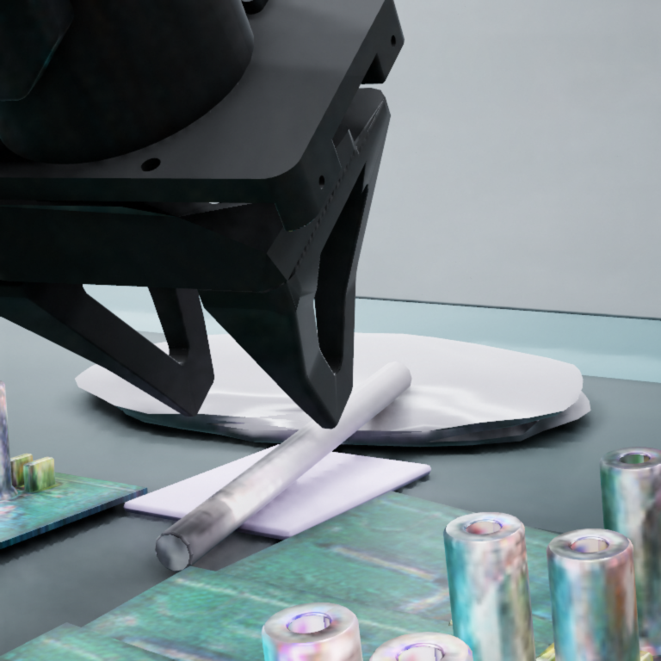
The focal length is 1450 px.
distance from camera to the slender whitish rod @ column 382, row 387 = 17 inches
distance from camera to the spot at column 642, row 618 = 9 inches
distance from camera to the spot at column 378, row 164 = 13 inches
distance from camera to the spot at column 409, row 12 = 28 inches
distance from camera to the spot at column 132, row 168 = 11 inches
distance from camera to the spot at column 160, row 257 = 11 inches
